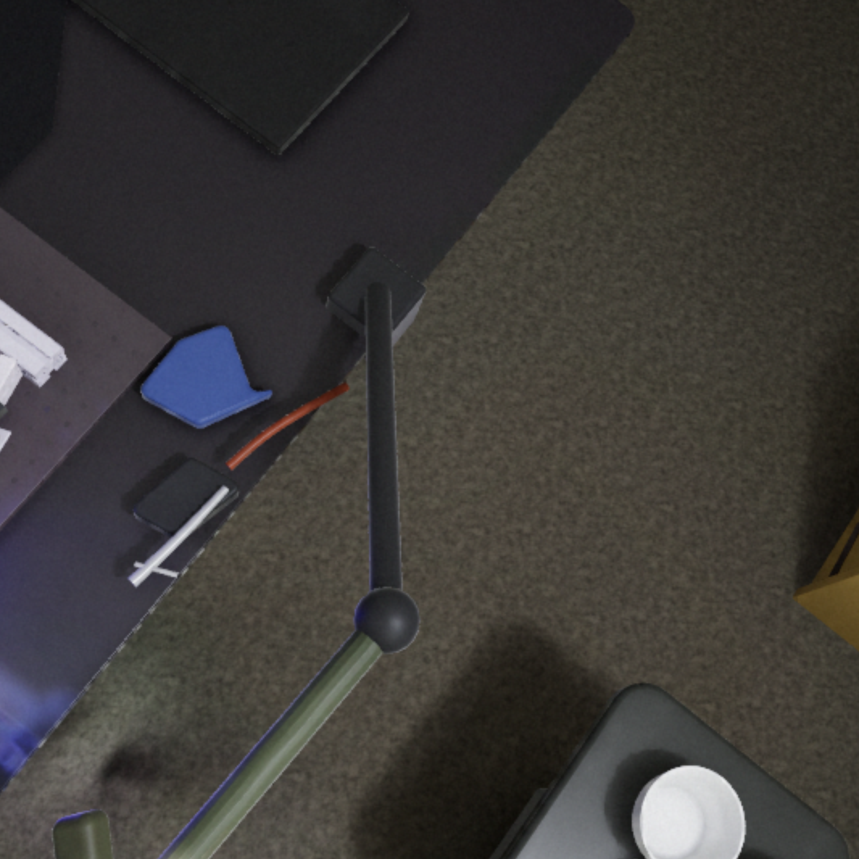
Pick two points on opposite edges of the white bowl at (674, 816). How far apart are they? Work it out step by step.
Real span ≈ 13.6 cm
Edges: (639, 850), (739, 800)
Span in the image = sqrt((739 - 639)^2 + (850 - 800)^2) = 112 px
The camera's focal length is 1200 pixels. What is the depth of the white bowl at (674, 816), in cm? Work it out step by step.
Depth = focal length * real span / span in the image = 1200 * 13.6 / 112 = 145.7 cm
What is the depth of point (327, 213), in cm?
135.9
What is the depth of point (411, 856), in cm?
187.4
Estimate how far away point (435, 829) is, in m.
1.89
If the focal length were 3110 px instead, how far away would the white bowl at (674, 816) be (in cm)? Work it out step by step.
Depth = focal length * real span / span in the image = 3110 * 13.6 / 112 = 377.6 cm
